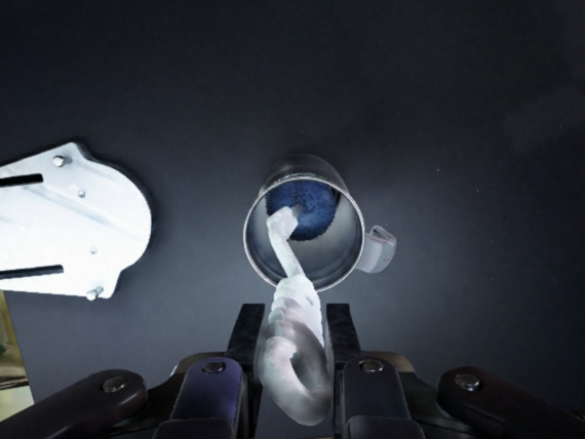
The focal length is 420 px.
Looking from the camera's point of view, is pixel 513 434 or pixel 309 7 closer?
pixel 513 434

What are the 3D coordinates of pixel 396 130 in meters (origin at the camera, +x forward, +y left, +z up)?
(0.495, -0.124, 0.105)

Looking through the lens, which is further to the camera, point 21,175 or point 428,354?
point 428,354

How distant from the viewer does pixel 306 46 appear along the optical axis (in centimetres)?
47.9

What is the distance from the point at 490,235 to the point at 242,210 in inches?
12.18

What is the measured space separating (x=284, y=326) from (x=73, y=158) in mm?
453

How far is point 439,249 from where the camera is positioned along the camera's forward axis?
522 mm

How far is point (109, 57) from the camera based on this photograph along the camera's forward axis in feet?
1.591

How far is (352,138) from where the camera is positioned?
498 mm

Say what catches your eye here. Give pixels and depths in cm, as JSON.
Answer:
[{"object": "flat white plate", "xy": [78, 221], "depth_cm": 50.1}, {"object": "white brush", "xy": [287, 348], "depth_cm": 10.7}]

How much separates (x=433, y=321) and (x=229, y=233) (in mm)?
287

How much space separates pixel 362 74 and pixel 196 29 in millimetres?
195

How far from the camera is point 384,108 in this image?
49.0 cm

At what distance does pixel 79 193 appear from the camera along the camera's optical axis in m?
0.494

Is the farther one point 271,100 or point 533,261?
point 533,261

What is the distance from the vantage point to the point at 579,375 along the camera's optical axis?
21.79 inches

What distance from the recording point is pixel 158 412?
8.3 centimetres

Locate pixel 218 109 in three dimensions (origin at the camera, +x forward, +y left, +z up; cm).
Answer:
(49.4, 8.7, 12.9)
